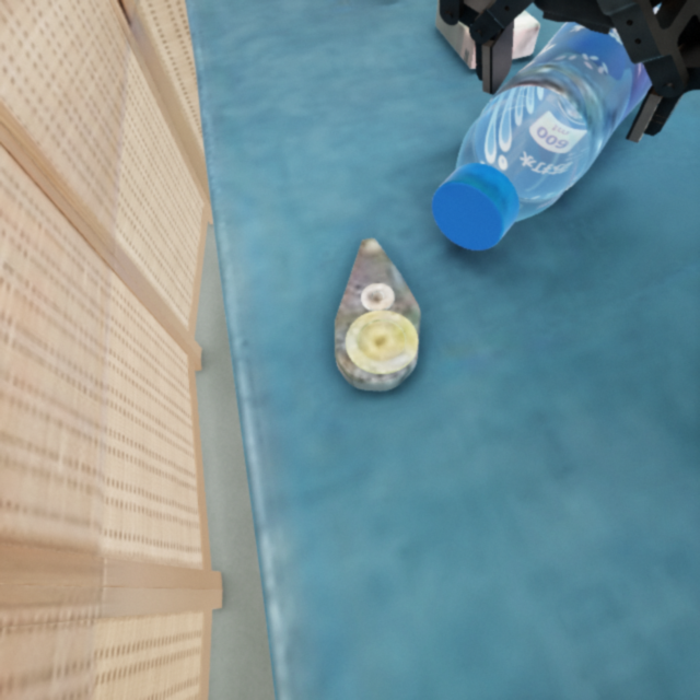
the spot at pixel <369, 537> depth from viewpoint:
7.0 in
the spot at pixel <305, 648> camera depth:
6.3 in
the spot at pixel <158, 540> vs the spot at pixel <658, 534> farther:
The spot at pixel <158, 540>
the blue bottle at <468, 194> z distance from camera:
7.9 in
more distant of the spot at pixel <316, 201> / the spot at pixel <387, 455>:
The spot at pixel <316, 201>
